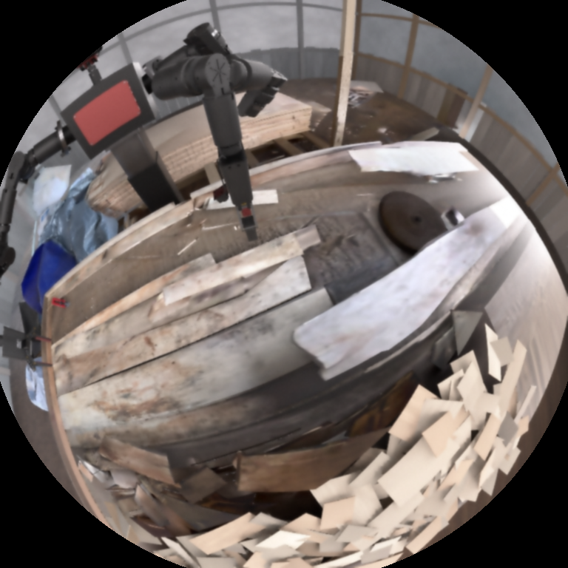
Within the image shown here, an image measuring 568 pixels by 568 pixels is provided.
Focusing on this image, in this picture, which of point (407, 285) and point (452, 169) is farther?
point (452, 169)

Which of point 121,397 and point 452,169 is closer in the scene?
point 121,397

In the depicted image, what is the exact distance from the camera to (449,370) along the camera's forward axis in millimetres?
343

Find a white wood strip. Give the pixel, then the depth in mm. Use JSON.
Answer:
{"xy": [265, 194], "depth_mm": 575}

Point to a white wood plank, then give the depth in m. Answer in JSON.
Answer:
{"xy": [389, 157], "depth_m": 0.563}

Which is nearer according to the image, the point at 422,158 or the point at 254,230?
the point at 254,230

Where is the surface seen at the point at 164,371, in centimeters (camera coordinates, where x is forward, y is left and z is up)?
(39.1, 27.4, -20.1)

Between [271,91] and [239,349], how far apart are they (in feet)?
2.053

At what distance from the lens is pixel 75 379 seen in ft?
1.204

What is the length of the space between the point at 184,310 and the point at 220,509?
1.500 ft

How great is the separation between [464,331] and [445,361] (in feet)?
0.302

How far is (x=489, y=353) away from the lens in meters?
0.296

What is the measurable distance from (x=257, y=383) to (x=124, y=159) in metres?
0.938

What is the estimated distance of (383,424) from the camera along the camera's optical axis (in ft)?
0.934

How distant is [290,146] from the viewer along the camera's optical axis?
1664 millimetres

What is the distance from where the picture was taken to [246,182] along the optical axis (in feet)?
1.022

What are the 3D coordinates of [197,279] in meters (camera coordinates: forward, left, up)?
(0.469, 0.210, 0.012)

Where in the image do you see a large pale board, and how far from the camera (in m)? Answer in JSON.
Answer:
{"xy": [250, 346], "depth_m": 0.408}

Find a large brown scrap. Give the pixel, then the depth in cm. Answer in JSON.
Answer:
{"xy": [299, 461], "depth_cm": 25.2}

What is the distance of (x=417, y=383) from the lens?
313 mm

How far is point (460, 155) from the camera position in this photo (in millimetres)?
624

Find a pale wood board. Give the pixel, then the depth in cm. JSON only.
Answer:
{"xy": [178, 335], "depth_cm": 42.6}
